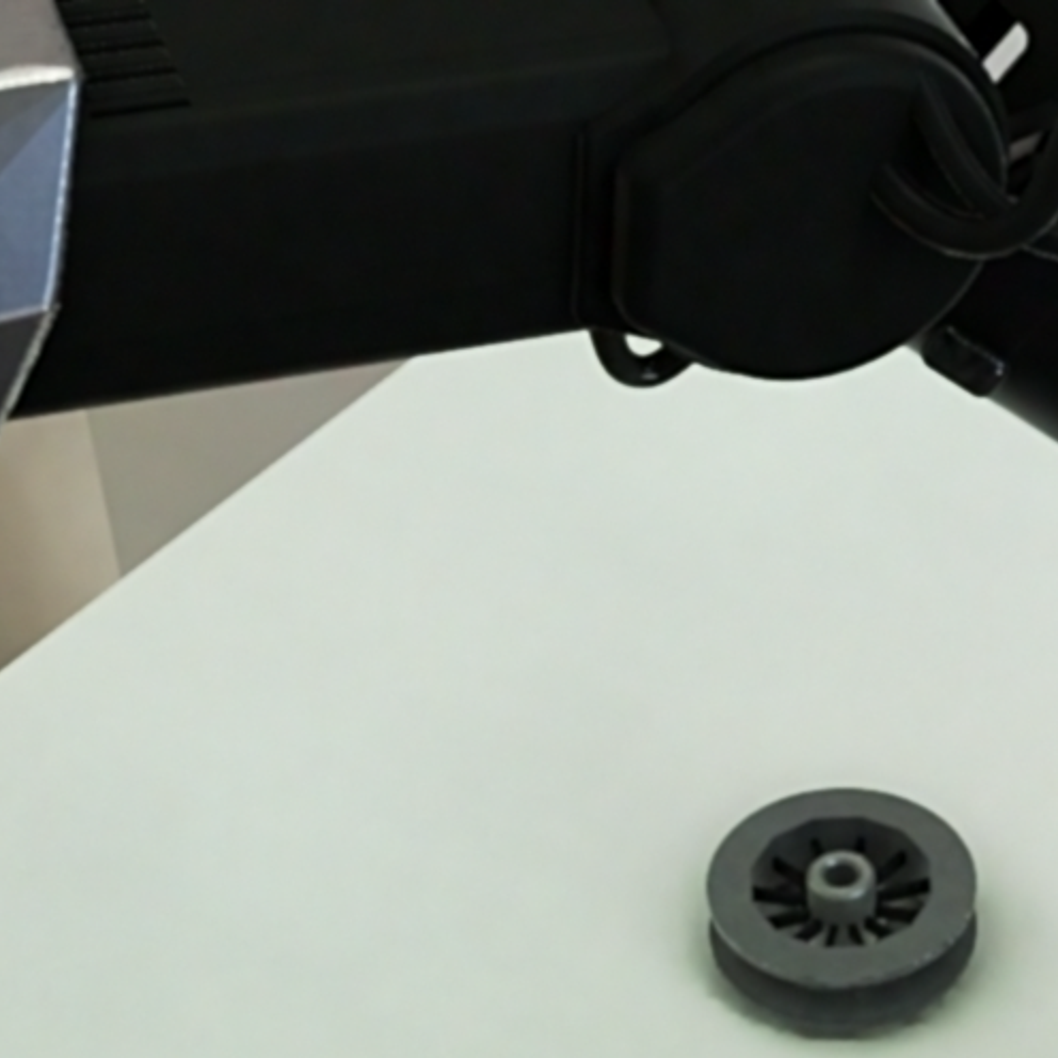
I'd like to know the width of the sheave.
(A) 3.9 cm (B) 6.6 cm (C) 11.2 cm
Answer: B
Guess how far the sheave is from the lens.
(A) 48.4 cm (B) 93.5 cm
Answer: B
